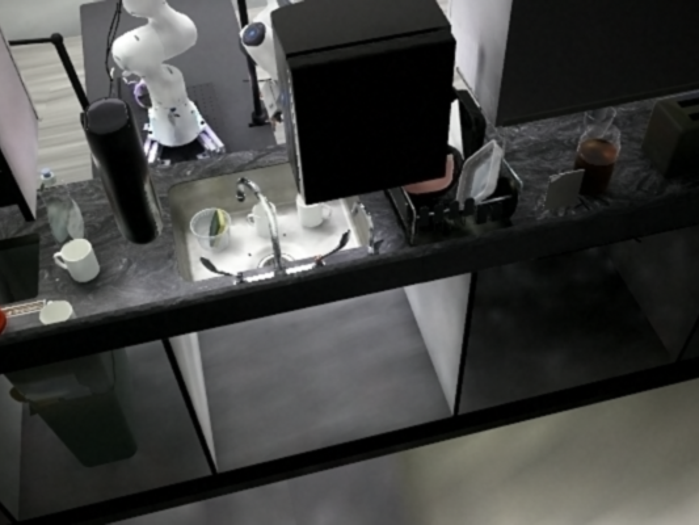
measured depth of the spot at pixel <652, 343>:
2.74 metres
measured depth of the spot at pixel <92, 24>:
3.05 metres
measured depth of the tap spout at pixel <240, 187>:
1.87 metres
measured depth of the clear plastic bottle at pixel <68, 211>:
1.98 metres
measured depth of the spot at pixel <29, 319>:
1.95 metres
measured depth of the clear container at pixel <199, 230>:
2.30 metres
